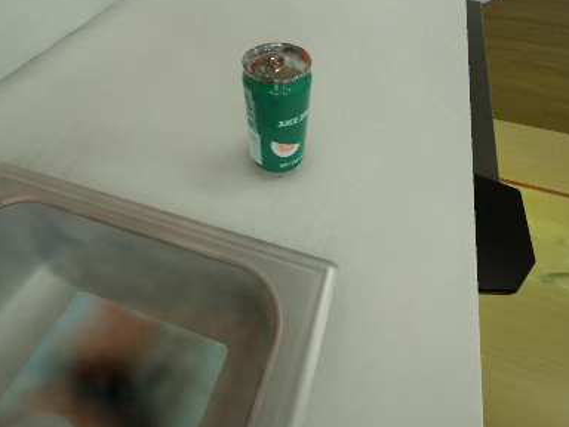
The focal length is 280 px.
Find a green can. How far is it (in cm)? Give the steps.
Position in the image: (283, 71)
Edges: (244, 108), (309, 108)
Apparent size = 309 - 244 = 65 px
True size: about 5.4 cm
Distance = focal length * true size / apparent size = 280 * 5.4 / 65 = 23.3 cm
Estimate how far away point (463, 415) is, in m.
0.183
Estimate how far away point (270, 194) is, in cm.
28.0
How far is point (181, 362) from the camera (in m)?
0.303
